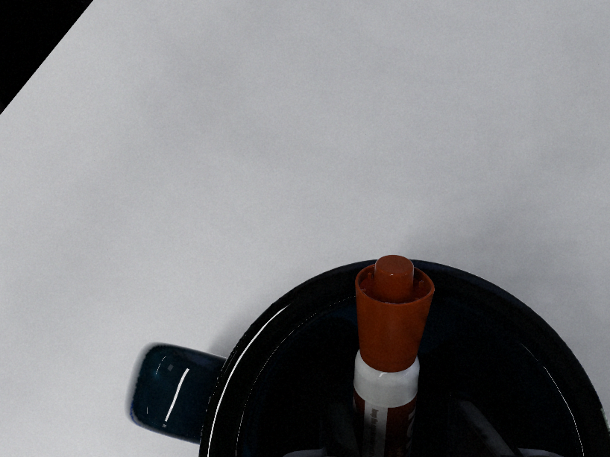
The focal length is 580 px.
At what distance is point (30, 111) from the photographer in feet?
0.900

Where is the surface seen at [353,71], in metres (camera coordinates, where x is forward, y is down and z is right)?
(0.285, -0.075, 0.023)

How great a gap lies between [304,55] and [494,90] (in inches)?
3.63

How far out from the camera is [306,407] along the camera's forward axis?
22.0cm

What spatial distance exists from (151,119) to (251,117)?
48 mm

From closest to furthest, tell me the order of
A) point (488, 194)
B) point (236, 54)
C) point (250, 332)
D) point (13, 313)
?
1. point (250, 332)
2. point (13, 313)
3. point (488, 194)
4. point (236, 54)

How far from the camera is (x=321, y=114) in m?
0.277

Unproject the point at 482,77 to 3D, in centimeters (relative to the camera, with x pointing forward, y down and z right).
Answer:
(28.5, -7.2, 8.4)

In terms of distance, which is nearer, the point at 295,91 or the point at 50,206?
the point at 50,206

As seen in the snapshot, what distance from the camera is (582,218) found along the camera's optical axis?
263 millimetres

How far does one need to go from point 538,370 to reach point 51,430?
0.609ft

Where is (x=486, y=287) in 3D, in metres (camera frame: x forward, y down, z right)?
(0.156, 0.016, 0.048)

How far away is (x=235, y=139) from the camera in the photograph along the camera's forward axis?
27.2 cm

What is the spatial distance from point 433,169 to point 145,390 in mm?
167

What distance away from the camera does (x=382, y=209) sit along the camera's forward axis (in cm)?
26.2

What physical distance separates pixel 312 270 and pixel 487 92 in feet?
0.397

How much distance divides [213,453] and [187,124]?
172 millimetres

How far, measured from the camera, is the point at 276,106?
0.278 metres

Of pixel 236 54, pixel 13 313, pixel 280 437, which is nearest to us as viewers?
pixel 280 437

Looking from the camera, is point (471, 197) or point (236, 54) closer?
point (471, 197)

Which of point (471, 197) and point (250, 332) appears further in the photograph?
point (471, 197)

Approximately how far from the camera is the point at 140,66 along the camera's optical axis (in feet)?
0.929

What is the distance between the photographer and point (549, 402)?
153 millimetres
